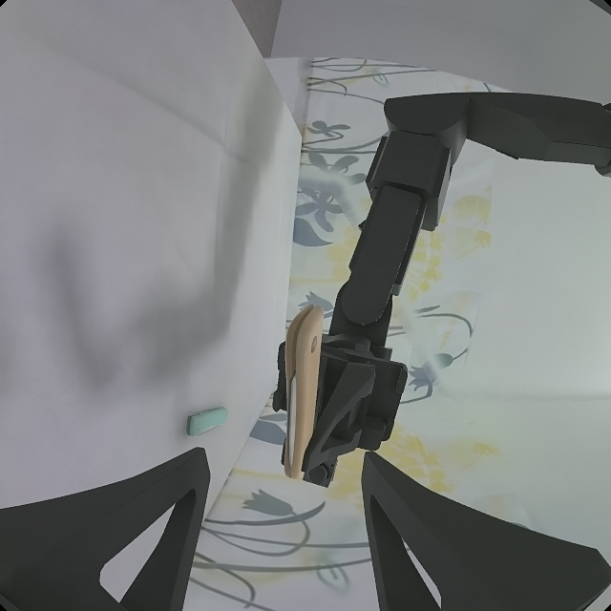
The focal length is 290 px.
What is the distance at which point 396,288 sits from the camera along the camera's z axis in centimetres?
29.9

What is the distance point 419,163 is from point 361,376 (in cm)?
23.7

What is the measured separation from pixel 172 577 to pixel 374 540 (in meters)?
0.057

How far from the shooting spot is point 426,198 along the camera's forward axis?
286 mm

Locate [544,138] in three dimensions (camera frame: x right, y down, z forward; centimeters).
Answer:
(30.1, -20.9, 24.1)

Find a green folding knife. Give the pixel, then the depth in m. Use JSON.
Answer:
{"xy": [206, 417], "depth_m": 0.284}

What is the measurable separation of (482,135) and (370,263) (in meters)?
0.273

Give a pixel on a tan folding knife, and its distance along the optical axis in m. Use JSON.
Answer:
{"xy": [304, 343], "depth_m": 0.101}

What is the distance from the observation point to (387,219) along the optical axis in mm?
285

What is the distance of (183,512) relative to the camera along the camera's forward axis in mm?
67

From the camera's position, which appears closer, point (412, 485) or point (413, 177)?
point (412, 485)

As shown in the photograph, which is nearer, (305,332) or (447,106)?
(305,332)

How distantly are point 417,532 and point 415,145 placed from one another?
34.5cm

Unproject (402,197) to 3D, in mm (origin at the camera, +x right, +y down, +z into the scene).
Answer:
(102, -114, 284)

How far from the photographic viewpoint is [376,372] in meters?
0.216

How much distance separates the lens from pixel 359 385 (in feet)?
0.582

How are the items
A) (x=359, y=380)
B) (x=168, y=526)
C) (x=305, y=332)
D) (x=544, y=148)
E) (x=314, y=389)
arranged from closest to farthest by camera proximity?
(x=168, y=526) → (x=305, y=332) → (x=314, y=389) → (x=359, y=380) → (x=544, y=148)

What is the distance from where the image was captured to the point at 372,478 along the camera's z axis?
0.235 ft

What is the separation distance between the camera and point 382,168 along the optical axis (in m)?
0.293
